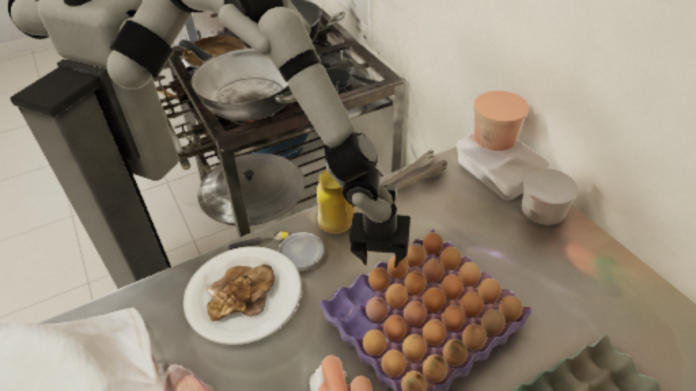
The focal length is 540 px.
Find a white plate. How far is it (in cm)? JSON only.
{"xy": [283, 300], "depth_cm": 107.2}
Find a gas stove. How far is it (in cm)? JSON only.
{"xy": [190, 150], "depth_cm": 163.2}
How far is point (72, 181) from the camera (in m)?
1.118
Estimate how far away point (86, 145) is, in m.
1.066
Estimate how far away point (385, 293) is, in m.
1.041
